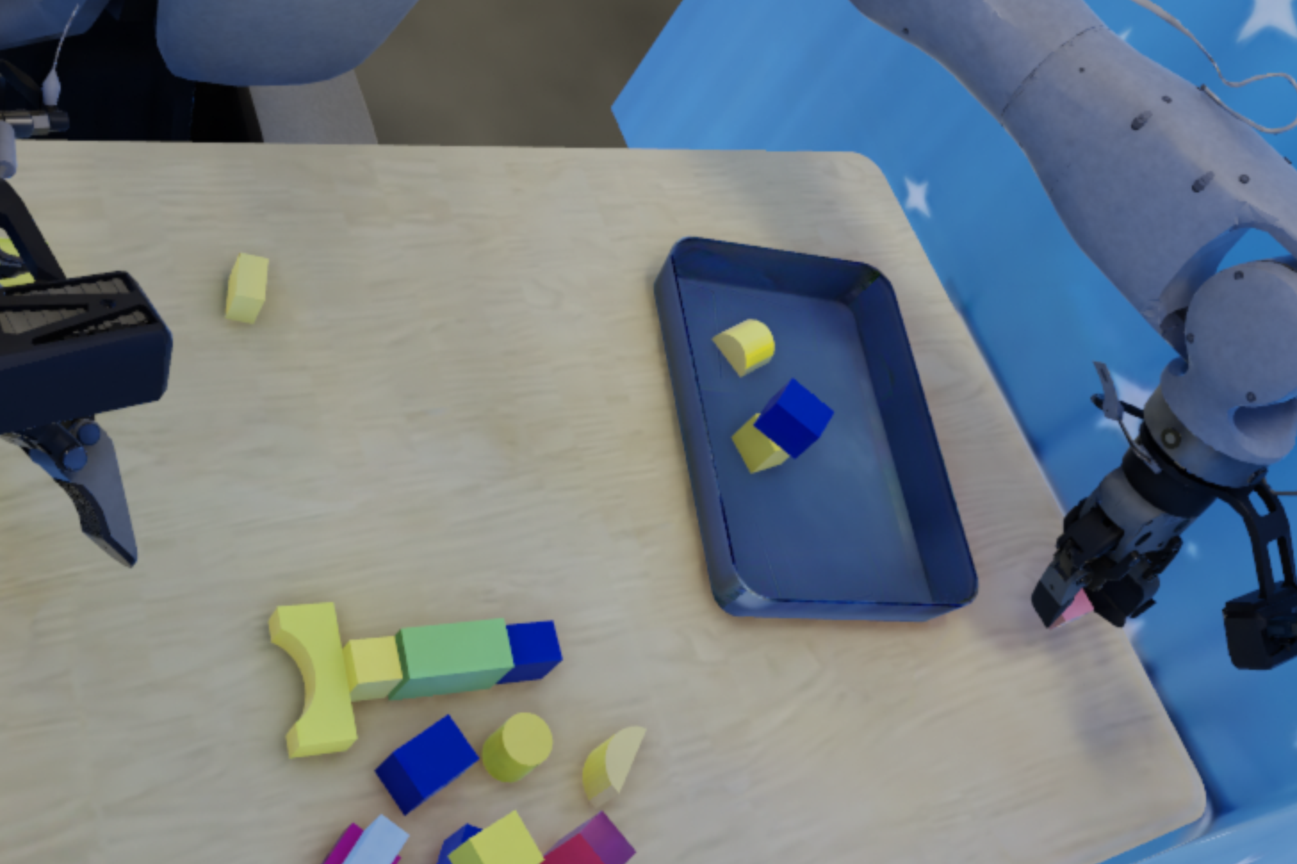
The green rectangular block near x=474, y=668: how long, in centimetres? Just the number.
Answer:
6.1
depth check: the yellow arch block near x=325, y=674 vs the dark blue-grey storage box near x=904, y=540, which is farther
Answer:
dark blue-grey storage box
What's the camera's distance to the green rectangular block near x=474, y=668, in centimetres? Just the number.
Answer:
78.1
